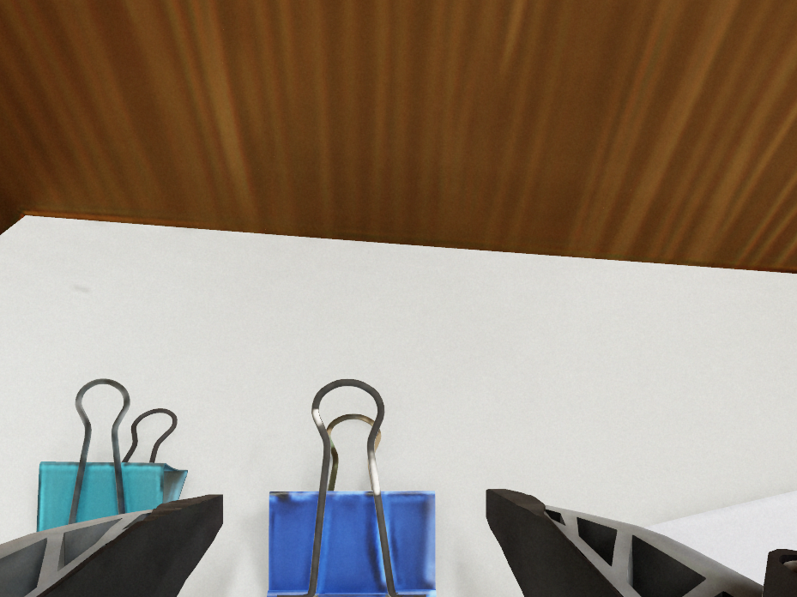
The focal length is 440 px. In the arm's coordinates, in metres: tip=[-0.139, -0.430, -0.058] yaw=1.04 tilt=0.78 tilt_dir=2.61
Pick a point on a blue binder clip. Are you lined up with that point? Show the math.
Blue binder clip: pixel (399, 523)
Where the gripper would land if it went straight down: (360, 559)
Offset right in the picture ≈ 0.012 m
Offset up in the picture ≈ 0.008 m
Picture right, in the arm's axes = (cos(yaw), sin(yaw)) = (cos(1.04), sin(1.04)) = (0.506, 0.862)
Picture up, in the arm's axes = (-sin(yaw), cos(yaw)) = (-0.862, 0.506)
Move = offset right · picture right + offset up · picture up = 0.012 · (0.506, 0.862) + 0.008 · (-0.862, 0.506) = (-0.001, 0.014) m
New position = tip + move = (-0.139, -0.430) + (-0.001, 0.014) = (-0.140, -0.416) m
Length of the move = √((-0.001)² + 0.014²) = 0.014 m
Lined up (within 0.02 m)? 0.014 < 0.02, so yes
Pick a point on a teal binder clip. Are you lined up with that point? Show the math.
Teal binder clip: pixel (161, 484)
Where the gripper would land if it went straight down: (360, 559)
Offset right in the picture ≈ -0.067 m
Offset up in the picture ≈ 0.021 m
Picture right, in the arm's axes = (cos(yaw), sin(yaw)) = (cos(1.04), sin(1.04)) = (0.506, 0.862)
Picture up, in the arm's axes = (-sin(yaw), cos(yaw)) = (-0.862, 0.506)
Move = offset right · picture right + offset up · picture up = -0.067 · (0.506, 0.862) + 0.021 · (-0.862, 0.506) = (-0.052, -0.047) m
New position = tip + move = (-0.139, -0.430) + (-0.052, -0.047) = (-0.191, -0.477) m
Length of the move = √((-0.052)² + (-0.047)²) = 0.070 m
Lined up (within 0.02 m)? 0.070 ≥ 0.02, so no
